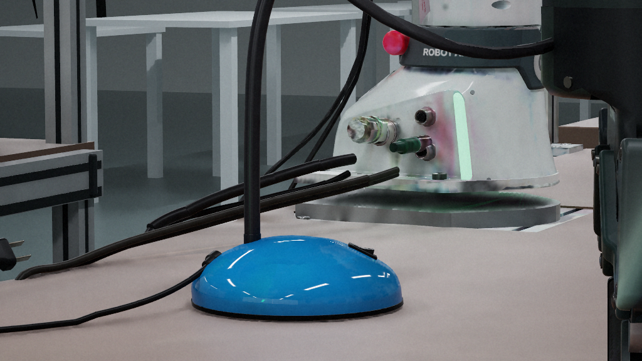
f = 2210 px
nearest to cam (the point at (477, 0)|the blue desk lamp near (224, 289)) ... blue desk lamp near (224, 289)
nearest to cam (the point at (389, 39)|the point at (456, 304)) ... point at (456, 304)
nearest to cam (the point at (70, 313)|the point at (464, 244)) ... point at (70, 313)
the black power cord near (75, 322) z distance from camera (cm) ... 139
3D distance between the point at (389, 39) and the blue desk lamp near (224, 289) (cm) ... 57
the black power cord near (75, 322) to the point at (464, 244) straight line (cm) ... 47
the point at (202, 338) camera range (cm) ... 135
